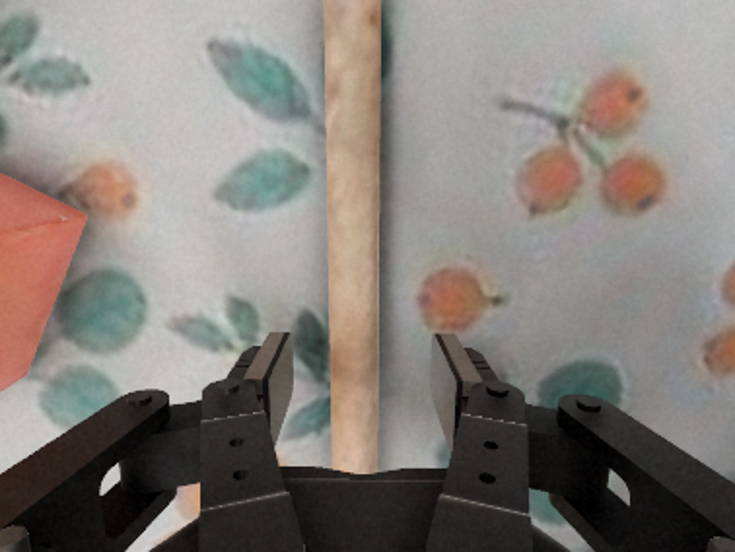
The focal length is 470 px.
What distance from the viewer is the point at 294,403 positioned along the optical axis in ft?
0.60

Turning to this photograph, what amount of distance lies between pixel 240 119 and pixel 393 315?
8.7 centimetres

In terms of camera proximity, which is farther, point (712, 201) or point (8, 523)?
point (712, 201)

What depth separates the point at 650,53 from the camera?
6.08 inches

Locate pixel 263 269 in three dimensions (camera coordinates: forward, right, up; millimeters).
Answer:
(169, -38, 3)

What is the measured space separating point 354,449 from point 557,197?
11.3cm

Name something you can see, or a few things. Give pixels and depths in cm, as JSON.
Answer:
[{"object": "wooden drumstick", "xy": [345, 175], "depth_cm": 14.5}]

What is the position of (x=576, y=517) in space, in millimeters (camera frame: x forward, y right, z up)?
(103, 44, -51)

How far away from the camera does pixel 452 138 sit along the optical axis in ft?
0.52

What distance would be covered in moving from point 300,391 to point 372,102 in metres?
0.11

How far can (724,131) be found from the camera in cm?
16.1

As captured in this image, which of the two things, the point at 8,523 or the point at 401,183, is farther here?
the point at 401,183

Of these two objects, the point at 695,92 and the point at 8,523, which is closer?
the point at 8,523

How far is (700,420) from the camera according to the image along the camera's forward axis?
0.19 m

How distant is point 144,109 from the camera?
6.07 inches

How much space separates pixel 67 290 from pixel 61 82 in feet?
0.24

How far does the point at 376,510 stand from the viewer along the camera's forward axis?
0.07m

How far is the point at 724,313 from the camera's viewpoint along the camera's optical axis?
0.18 metres
